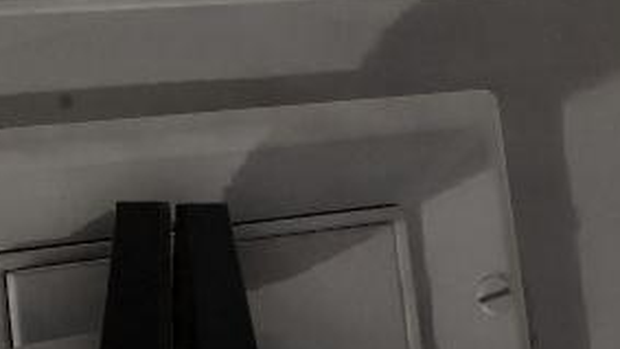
> please estimate depth for pixel [130, 49]
I need it in cm.
11.4 centimetres
> Say the depth of pixel [12, 18]. I need it in cm.
10.6 centimetres
> What's the depth of pixel [226, 14] in this frame in cm?
12.1 centimetres
> Is pixel [5, 5] less than 7 centimetres from the camera? (yes/no)
No
> Say the depth of pixel [494, 119]. I need it in cm.
13.3 centimetres
> What's the depth of pixel [480, 3] in this frame in cm?
14.3 centimetres
